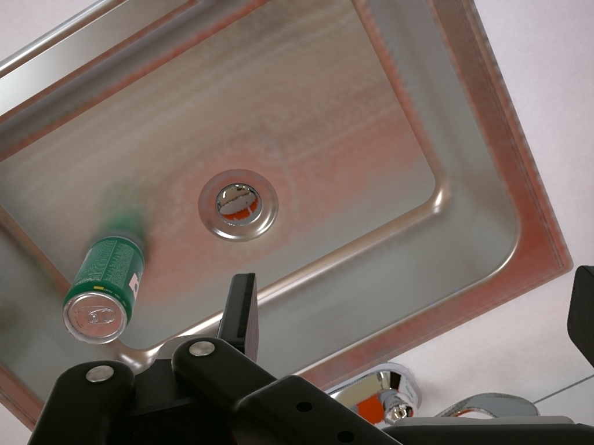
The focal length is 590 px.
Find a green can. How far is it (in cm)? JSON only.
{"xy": [104, 316], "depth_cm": 47.9}
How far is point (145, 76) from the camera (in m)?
0.50
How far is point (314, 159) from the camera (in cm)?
54.4
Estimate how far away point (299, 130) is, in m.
0.53
